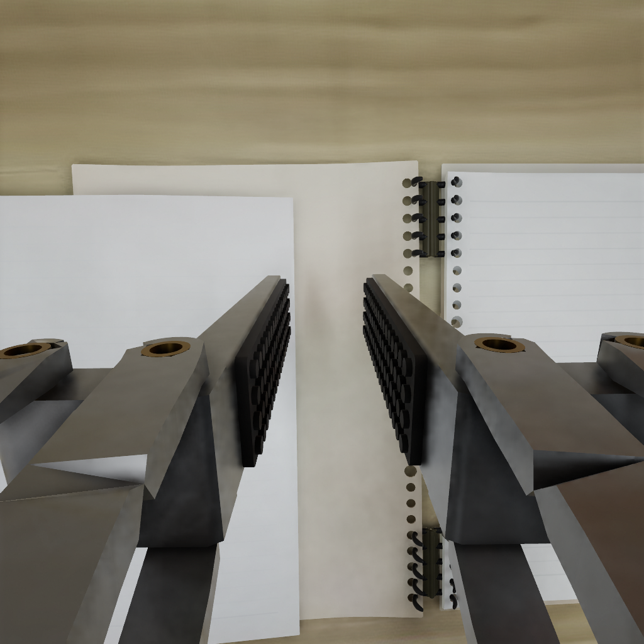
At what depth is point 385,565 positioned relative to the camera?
0.23 meters

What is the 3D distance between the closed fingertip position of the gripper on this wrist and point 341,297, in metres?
0.09

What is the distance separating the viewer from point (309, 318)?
225 mm

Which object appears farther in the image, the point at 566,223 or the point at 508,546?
the point at 566,223

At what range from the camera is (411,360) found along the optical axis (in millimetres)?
65

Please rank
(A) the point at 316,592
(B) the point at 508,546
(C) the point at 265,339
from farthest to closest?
1. (A) the point at 316,592
2. (C) the point at 265,339
3. (B) the point at 508,546

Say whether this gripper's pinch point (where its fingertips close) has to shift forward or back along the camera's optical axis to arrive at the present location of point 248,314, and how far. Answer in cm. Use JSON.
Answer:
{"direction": "back", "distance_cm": 4.8}

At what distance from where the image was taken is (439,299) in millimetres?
230

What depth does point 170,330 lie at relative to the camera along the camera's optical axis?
215 millimetres

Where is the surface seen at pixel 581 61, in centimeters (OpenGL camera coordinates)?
(14.5, 14.6, -22.5)

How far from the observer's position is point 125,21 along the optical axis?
212 mm

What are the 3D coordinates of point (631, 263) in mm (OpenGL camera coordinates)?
(176, 33, -229)

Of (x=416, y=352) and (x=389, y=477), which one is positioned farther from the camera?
(x=389, y=477)

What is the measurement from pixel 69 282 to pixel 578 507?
0.790 ft

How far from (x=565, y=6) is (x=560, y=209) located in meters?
0.11

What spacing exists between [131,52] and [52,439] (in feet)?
0.82

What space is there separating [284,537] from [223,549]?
0.04 m

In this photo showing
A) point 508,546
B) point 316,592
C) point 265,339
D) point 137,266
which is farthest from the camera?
point 316,592

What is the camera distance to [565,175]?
224mm

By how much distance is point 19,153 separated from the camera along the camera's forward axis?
0.701 ft

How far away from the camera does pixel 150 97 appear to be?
215 mm

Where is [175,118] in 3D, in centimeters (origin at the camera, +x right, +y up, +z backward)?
(-7.9, 11.0, -21.6)

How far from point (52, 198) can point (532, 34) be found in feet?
0.90

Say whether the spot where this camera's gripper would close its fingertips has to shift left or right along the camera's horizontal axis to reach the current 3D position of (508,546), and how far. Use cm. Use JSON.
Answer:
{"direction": "right", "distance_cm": 2.4}

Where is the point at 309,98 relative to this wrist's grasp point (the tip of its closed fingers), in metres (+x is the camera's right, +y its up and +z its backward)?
(-0.008, 0.118, -0.086)

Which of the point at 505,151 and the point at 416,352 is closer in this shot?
the point at 416,352
